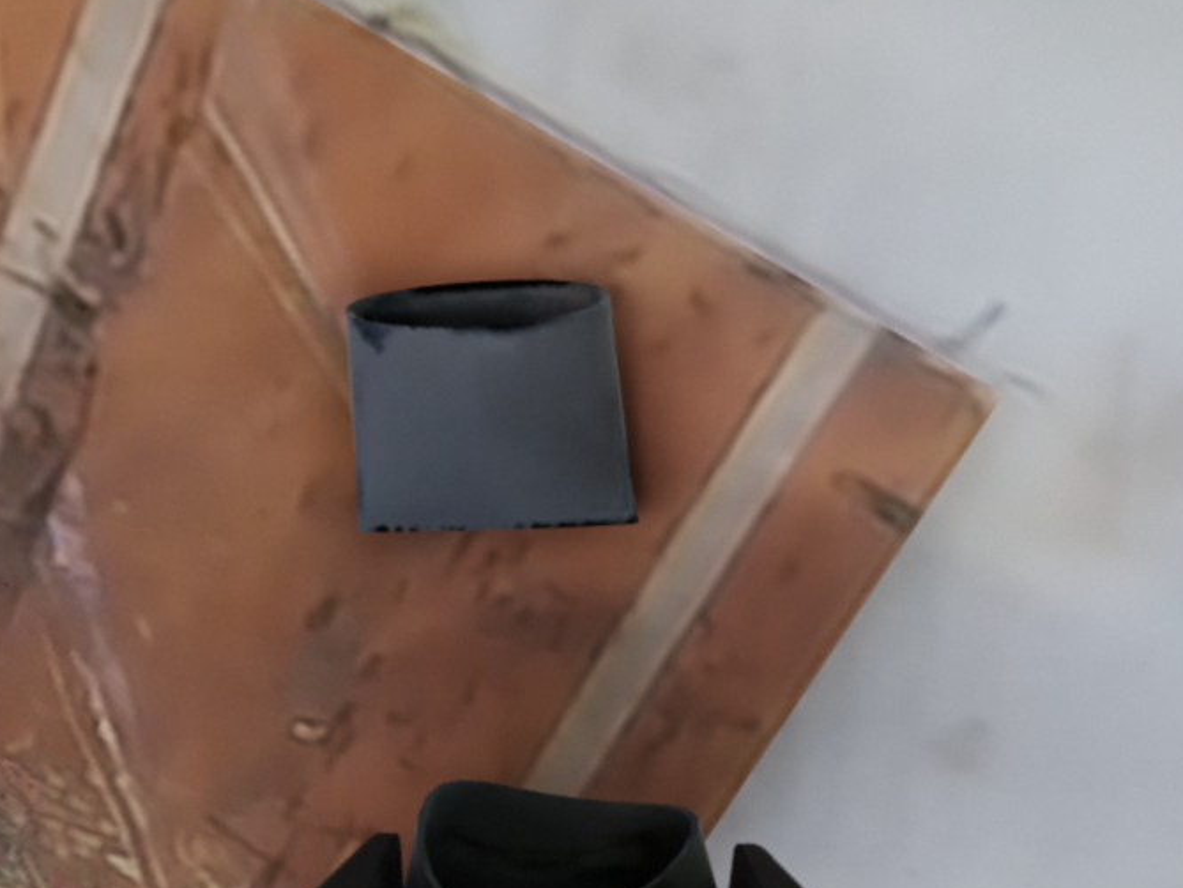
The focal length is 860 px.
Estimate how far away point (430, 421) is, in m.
0.113
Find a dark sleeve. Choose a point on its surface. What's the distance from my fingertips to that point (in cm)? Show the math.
Where the fingertips would meet: pixel (565, 877), depth ≈ 10.5 cm
Dark sleeve: pixel (444, 418), depth ≈ 11.2 cm
Ahead = object depth - fingertip depth = 11.2 - 10.5 = 0.7 cm
Right of the fingertips ≈ -1.6 cm
Down from the fingertips ≈ -5.7 cm
Straight-line distance = √(ahead² + right² + down²) = √(0.7² + (-1.6)² + (-5.7)²) = 6.0 cm
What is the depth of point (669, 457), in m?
0.132
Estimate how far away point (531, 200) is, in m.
0.123
